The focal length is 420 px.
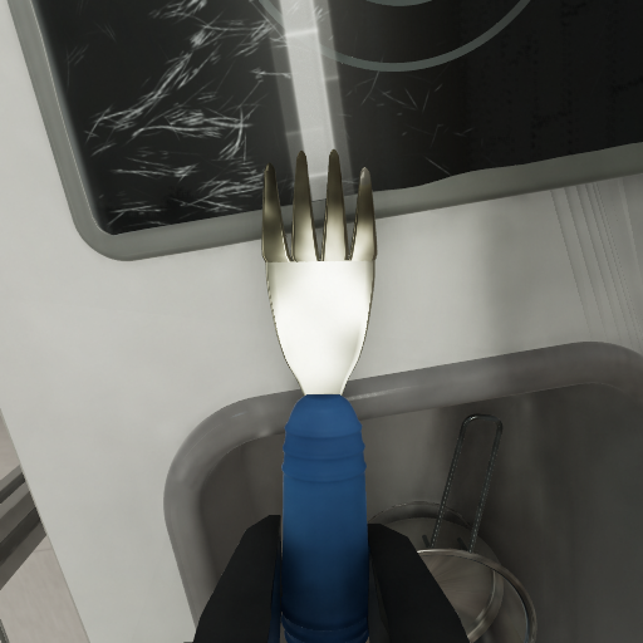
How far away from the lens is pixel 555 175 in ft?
0.39

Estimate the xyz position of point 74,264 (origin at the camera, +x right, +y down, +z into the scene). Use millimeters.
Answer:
(-74, -17, 125)

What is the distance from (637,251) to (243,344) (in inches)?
4.93

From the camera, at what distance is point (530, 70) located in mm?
112

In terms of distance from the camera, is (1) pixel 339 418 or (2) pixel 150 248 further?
(2) pixel 150 248

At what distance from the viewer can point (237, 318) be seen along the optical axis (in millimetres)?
130

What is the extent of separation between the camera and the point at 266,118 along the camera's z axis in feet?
0.37

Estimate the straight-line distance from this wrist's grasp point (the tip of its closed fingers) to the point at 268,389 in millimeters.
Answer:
49

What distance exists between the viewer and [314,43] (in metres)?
0.11

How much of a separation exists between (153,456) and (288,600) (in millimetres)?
66

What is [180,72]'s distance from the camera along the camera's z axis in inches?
4.33

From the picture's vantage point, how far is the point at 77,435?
138 mm

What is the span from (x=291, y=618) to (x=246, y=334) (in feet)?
0.25

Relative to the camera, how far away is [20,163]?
0.12 m

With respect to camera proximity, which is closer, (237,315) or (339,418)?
(339,418)

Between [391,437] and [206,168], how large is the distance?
0.474 ft

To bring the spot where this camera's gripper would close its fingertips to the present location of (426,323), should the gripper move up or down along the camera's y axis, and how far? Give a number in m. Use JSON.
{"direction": "up", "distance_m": 0.061}

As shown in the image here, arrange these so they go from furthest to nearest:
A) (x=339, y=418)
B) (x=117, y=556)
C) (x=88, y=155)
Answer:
1. (x=117, y=556)
2. (x=88, y=155)
3. (x=339, y=418)

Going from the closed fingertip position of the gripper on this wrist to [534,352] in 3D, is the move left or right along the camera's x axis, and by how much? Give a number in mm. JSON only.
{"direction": "right", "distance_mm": 67}

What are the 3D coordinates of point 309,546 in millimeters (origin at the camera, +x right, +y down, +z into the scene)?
(-3, 51, 95)

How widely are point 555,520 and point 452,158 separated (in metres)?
0.19

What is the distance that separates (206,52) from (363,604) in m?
0.14

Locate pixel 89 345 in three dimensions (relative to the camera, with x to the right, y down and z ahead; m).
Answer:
(-0.073, 0.008, 0.131)

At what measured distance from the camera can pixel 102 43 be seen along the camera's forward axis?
0.11 meters

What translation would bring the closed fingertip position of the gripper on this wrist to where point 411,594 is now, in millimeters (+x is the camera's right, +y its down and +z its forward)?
(17, -6, -28)

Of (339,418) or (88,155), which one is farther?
(88,155)

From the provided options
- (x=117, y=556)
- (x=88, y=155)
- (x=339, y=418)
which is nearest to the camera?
(x=339, y=418)
